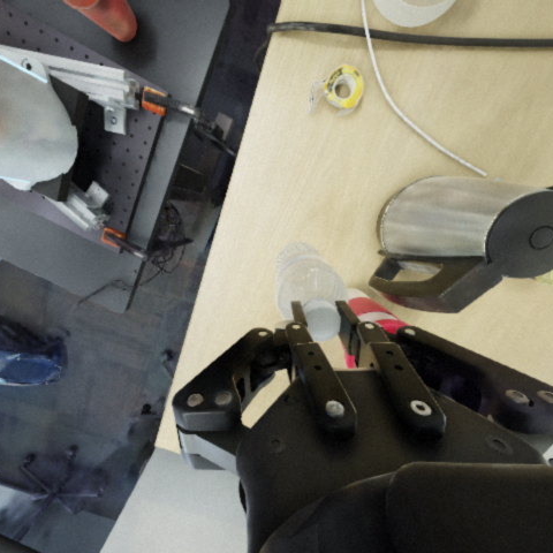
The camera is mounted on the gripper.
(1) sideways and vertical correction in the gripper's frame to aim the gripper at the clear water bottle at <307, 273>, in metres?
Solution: left: 0.006 metres and up: 0.024 metres
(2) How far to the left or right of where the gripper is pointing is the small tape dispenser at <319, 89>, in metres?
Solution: right: 0.028 metres
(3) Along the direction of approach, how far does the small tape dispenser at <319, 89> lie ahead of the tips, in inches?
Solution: 8.9 inches
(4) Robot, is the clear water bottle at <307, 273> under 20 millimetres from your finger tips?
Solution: no
